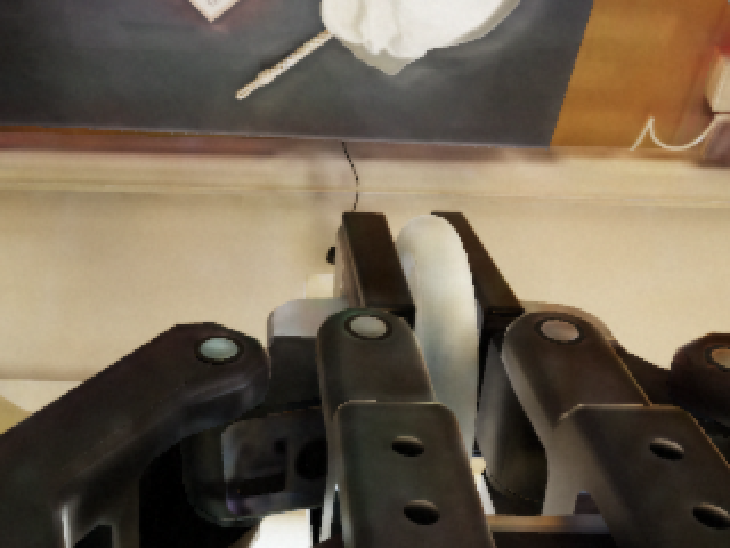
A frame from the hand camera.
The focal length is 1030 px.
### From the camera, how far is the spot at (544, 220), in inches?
74.3 inches.

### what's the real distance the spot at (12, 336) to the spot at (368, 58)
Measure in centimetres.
About 74.1 centimetres, straight-line.

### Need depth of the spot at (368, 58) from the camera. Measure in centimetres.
123.9 centimetres from the camera.

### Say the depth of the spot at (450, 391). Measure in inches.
That's 5.1 inches.

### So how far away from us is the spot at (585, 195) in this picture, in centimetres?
Depth: 189.5 centimetres.

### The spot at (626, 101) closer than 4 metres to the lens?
Yes

